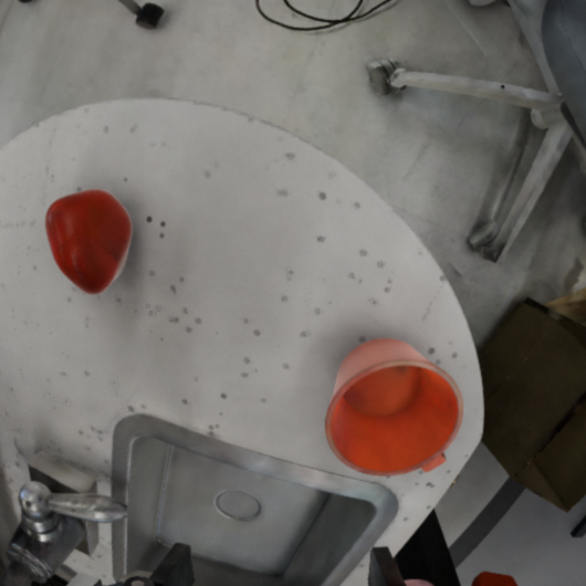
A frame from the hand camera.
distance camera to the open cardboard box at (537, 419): 490 millimetres.
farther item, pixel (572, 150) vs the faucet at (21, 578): Pixel (572, 150).
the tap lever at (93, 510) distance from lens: 178 millimetres.
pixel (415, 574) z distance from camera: 418 millimetres.
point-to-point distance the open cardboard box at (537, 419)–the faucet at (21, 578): 680 millimetres.
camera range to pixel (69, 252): 126 millimetres.
